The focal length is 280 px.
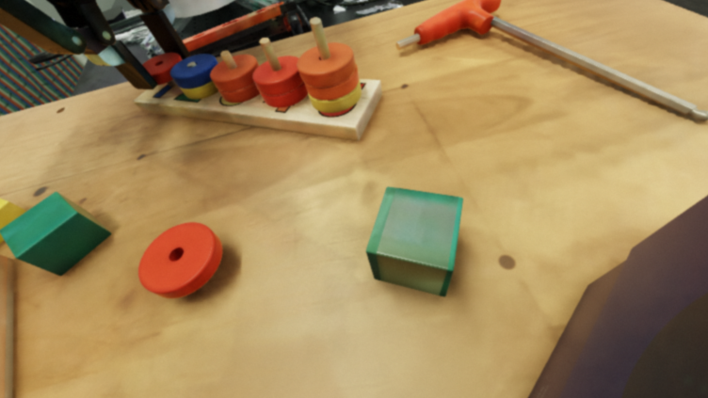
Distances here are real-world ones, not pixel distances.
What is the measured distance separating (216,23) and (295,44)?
393 millimetres

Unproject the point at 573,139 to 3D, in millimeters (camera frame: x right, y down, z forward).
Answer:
(126, -34, 160)

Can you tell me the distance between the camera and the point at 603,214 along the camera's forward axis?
0.432 feet

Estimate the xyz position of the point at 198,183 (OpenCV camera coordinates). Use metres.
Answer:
(-0.105, -0.010, 0.192)

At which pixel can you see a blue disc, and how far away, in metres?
(185, 79), 0.217 metres

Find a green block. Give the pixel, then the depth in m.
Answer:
(425, 236), 0.107 m

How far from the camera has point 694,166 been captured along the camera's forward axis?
0.453 feet

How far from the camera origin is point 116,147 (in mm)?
235

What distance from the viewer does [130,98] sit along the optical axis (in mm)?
284

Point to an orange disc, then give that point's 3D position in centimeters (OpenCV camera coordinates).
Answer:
(324,76), at (-1.7, -7.2, 16.7)

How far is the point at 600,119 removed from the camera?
0.17 metres

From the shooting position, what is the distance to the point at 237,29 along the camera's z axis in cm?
47.7

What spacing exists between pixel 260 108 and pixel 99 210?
0.13 meters

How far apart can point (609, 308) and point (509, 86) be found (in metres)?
0.17

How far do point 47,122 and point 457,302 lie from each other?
1.312 ft

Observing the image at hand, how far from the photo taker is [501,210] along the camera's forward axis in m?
0.14

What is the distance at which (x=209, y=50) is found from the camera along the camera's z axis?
0.48 m

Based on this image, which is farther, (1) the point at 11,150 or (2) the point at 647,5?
(1) the point at 11,150

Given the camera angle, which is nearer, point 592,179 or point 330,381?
point 330,381
